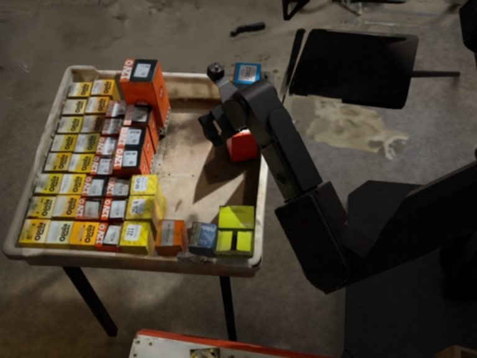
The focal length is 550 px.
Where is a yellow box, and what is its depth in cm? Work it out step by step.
Pixel: (101, 87)
Endpoints: (91, 89), (117, 89)
Size in pixels = 117 - 91 = 26 px
Physical size ~ 6.6 cm
Depth = focal length * physical size / size in pixels = 550 * 6.6 / 26 = 139.6 cm
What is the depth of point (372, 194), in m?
1.70
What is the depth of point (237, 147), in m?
1.29
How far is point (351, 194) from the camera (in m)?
1.70
